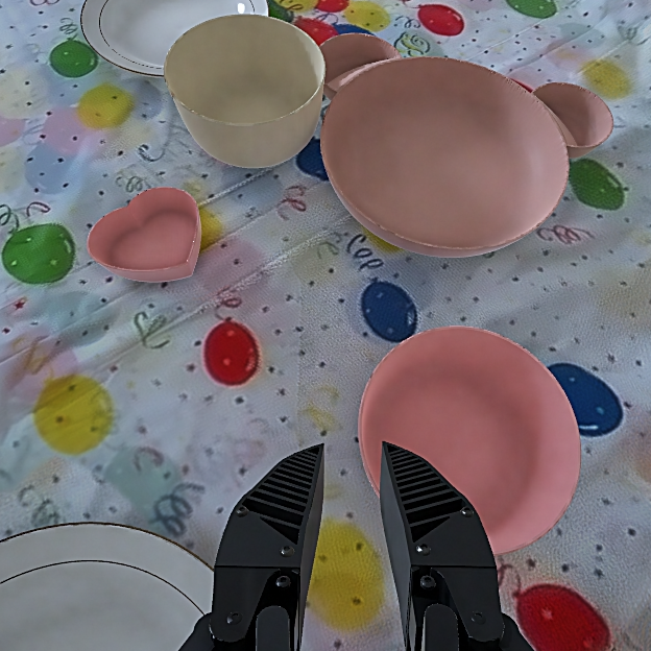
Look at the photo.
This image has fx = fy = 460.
How far is the pink heart dish at 166,214 from where the picture was taken? Roughly is fine.
~13 inches
How far from the pink heart dish at 166,214 is pixel 443,504? Roughly is fine.
~11 inches
Quick check: how far is pixel 463,621 from the cream bowl at 234,94? Roughly is fine.
~15 inches
Could you estimate how far pixel 515,427 is from the camera? Roughly is fine.
~10 inches
Is the pink bear shaped plate at 491,173 located more distant from the camera compared to pixel 443,504? True or false?
True
the depth at the cream bowl at 234,94? Roughly is fine.
~14 inches
